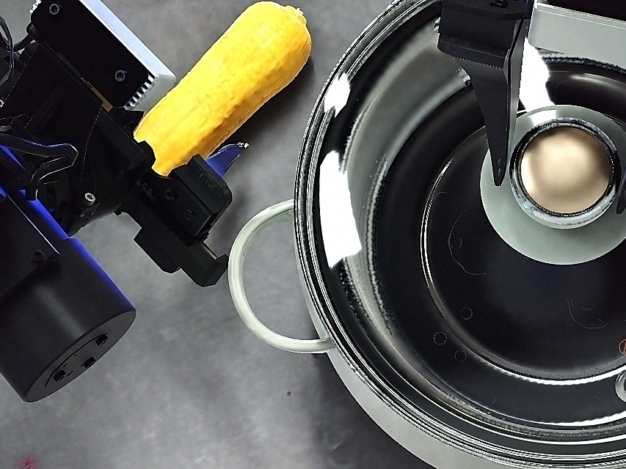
**What's the depth of the spot at (221, 440) in this frame? Use mm. Reply in plain English.**
Looks like 970 mm.

**How far away does the spot at (287, 318) sit from the point where this was shot? Use mm. Reply in plain English.**
Around 980 mm.

**i need the depth for the spot at (267, 13)
Use mm. Reply in plain English.**
Around 974 mm.

**For this image, determine the depth of the spot at (209, 293). Use mm. Reply in plain English.**
It's roughly 986 mm from the lens.

**I'd like the distance from the camera to the spot at (318, 23). Use mm. Reply in plain English.**
Around 1010 mm.

